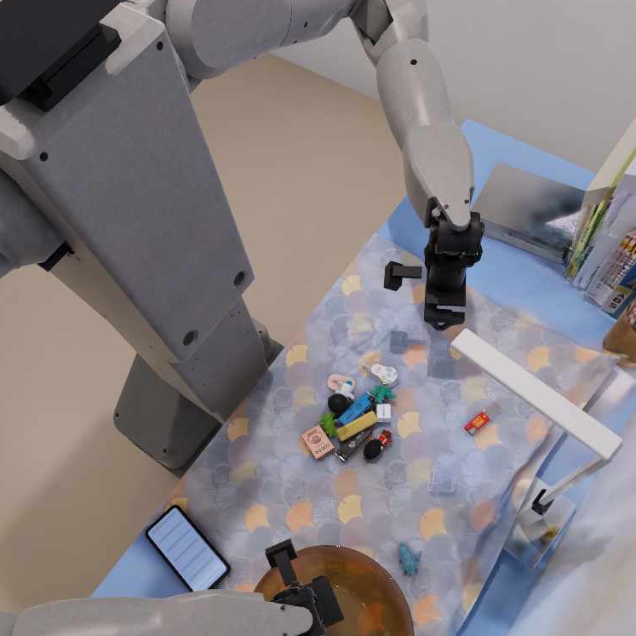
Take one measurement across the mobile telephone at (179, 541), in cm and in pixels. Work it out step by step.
Real size ≈ 16.5 cm
Edges: (158, 517), (216, 585)
Apparent size = √((216 − 158)² + (585 − 517)²) = 89 px
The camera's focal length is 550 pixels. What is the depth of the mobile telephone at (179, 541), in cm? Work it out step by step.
Depth = focal length × real size ÷ apparent size = 550 × 16.5 ÷ 89 = 102.0 cm
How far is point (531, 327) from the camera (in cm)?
109.8
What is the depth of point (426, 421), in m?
1.049
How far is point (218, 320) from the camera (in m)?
0.851
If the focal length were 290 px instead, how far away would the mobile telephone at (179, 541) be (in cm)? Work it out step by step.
Depth = focal length × real size ÷ apparent size = 290 × 16.5 ÷ 89 = 53.8 cm
